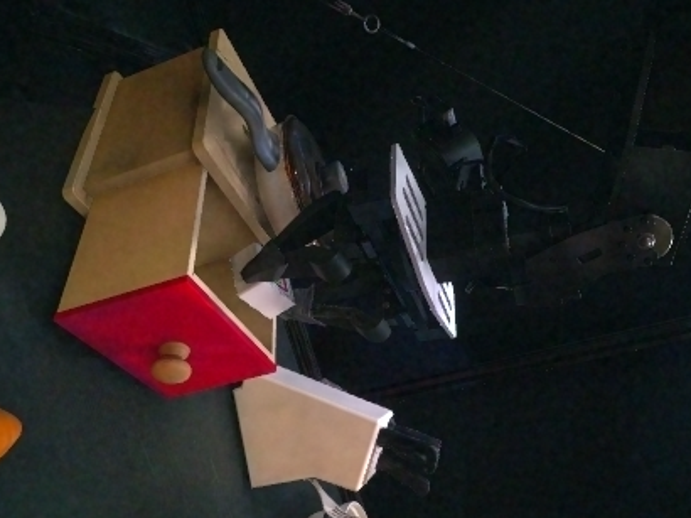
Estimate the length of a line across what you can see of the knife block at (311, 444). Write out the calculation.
Physical size ≈ 12.8 cm
Edge pixels: (237, 415), (367, 467)
Size in the image = √((367 - 237)² + (467 - 415)²) = 140 px
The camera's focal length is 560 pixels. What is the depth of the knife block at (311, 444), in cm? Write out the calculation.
Distance from the camera = focal length · physical size / size in the image = 560 · 12.8 / 140 = 51.2 cm
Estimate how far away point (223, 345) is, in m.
0.358
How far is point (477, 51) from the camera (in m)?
0.640
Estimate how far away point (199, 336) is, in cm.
34.9
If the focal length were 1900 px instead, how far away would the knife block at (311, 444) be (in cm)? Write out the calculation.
Distance from the camera = focal length · physical size / size in the image = 1900 · 12.8 / 140 = 173.7 cm
